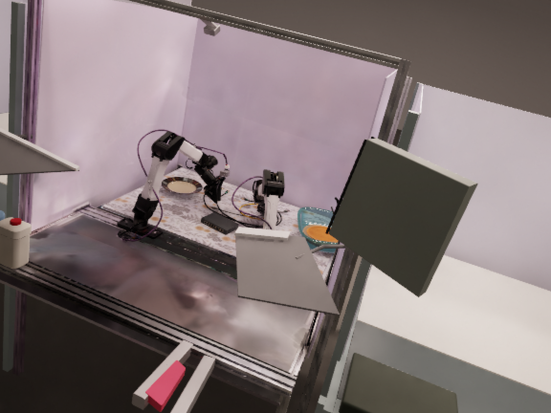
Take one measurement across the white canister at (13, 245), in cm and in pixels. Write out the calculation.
True size ≈ 18.1 cm
Opposite edges: (13, 218), (13, 268)
Size in the image = 268 − 218 = 50 px
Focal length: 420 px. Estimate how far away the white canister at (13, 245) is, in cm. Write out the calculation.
Depth = focal length × true size / size in the image = 420 × 18.1 / 50 = 152.0 cm
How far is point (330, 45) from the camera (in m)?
1.217
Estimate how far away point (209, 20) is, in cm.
129.1
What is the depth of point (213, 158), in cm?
216.7
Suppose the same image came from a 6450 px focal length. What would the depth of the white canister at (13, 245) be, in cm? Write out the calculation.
Depth = focal length × true size / size in the image = 6450 × 18.1 / 50 = 2334.9 cm
